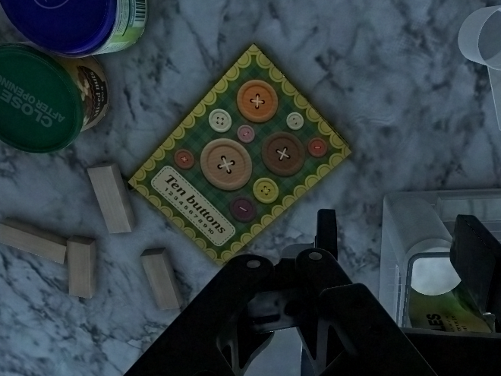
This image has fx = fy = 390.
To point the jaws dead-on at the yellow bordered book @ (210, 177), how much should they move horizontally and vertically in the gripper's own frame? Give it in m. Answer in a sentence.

The sideways and vertical offset from the gripper's axis to the yellow bordered book @ (210, 177) is 0.14 m left and 0.05 m down.

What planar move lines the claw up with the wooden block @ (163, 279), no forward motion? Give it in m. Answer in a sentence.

The alignment correction needed for the wooden block @ (163, 279) in the gripper's own frame is 0.20 m left and 0.18 m down.

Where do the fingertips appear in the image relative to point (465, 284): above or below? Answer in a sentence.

In the image, the fingertips are above point (465, 284).

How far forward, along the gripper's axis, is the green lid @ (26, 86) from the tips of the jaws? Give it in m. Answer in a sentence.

Projected onto the approach axis, the distance from the fingertips to the green lid @ (26, 86) comes to 0.16 m.

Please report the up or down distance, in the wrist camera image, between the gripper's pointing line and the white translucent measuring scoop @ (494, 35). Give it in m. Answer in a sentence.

Viewed through the wrist-mounted camera, the white translucent measuring scoop @ (494, 35) is displaced vertically from the gripper's boresight by 0.08 m up.

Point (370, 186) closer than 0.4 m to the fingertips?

yes

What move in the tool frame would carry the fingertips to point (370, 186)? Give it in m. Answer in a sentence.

The hand-frame displacement from the fingertips to point (370, 186) is 0.02 m right, 0.06 m down and 0.23 m forward.

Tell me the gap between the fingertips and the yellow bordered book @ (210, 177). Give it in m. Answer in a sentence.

The gap between the jaw tips and the yellow bordered book @ (210, 177) is about 0.26 m.

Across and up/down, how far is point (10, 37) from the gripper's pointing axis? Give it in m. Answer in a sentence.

The alignment correction needed for point (10, 37) in the gripper frame is 0.32 m left and 0.08 m up.

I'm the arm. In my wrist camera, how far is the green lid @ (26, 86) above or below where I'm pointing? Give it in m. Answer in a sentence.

On the wrist cam picture, the green lid @ (26, 86) is away from where the fingers aim, vertically, by 0.04 m up.

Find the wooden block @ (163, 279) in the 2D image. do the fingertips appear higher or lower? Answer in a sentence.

In the 2D image, the fingertips appear higher than the wooden block @ (163, 279).

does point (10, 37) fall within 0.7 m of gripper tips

yes

